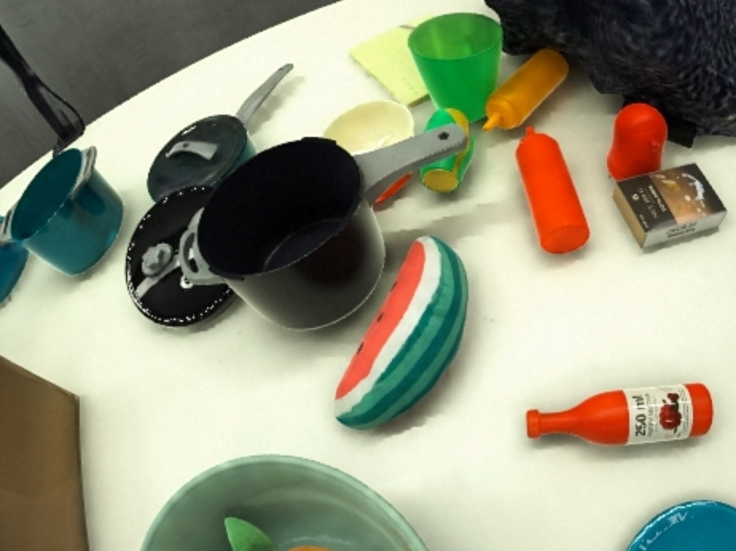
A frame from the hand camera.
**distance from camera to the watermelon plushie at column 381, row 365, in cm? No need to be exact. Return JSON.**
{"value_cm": 27}

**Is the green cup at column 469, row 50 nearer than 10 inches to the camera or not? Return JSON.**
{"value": false}

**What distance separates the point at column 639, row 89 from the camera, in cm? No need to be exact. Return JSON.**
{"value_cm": 34}

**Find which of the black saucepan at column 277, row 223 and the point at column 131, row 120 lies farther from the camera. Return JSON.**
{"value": "point at column 131, row 120"}

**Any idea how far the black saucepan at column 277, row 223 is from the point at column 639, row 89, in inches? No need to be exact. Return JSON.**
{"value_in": 13}

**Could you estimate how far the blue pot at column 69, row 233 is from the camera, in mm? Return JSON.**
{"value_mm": 411}

